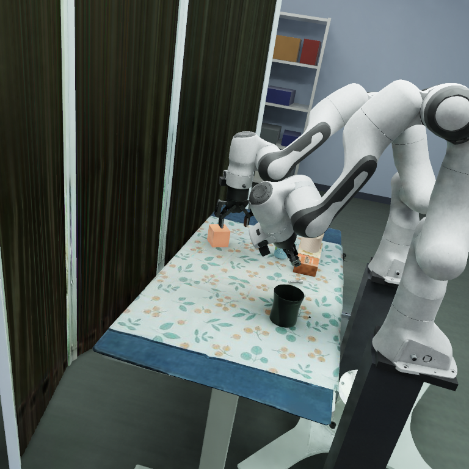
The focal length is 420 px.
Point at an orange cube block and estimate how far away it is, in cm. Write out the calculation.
Pixel: (220, 239)
Edge pixels: (207, 235), (230, 235)
Apparent size = 230 - 207 = 23 px
Real size ≈ 9.4 cm
Distance from the camera = focal length * real size / apparent size = 420 * 9.4 / 23 = 171.7 cm
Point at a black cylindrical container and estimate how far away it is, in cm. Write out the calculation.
Pixel: (290, 306)
Edge pixels: (278, 325), (291, 285)
Apparent size = sqrt((291 - 278)^2 + (325 - 285)^2) = 42 px
Real size ≈ 12.8 cm
Distance from the camera = focal length * real size / apparent size = 420 * 12.8 / 42 = 128.0 cm
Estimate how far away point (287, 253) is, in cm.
124.9
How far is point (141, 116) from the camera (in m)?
1.758
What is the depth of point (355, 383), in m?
1.302
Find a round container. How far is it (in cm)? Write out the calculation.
Pixel: (310, 248)
Edge pixels: (300, 244), (320, 245)
Apparent size = sqrt((320 - 300)^2 + (245 - 244)^2) = 20 px
Real size ≈ 7.6 cm
Distance from the camera = focal length * real size / apparent size = 420 * 7.6 / 20 = 159.6 cm
